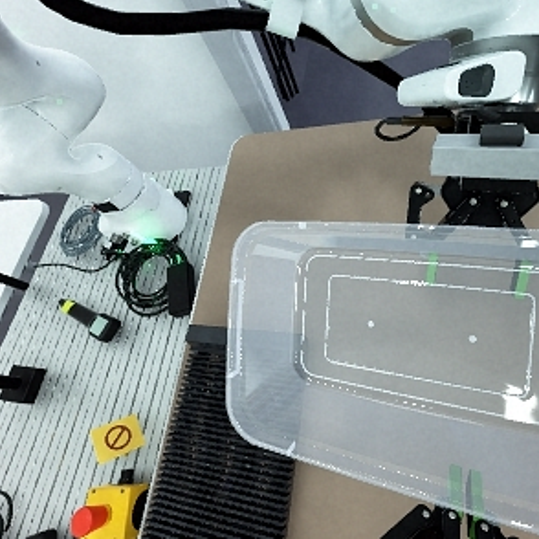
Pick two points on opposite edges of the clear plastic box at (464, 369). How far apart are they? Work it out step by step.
True size ≈ 21.3 cm
Edges: (456, 511), (474, 227)
Size in pixels = √((474 − 456)² + (511 − 227)²) = 285 px
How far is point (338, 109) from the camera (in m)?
1.932
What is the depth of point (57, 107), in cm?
54.3
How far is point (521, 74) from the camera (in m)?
0.272
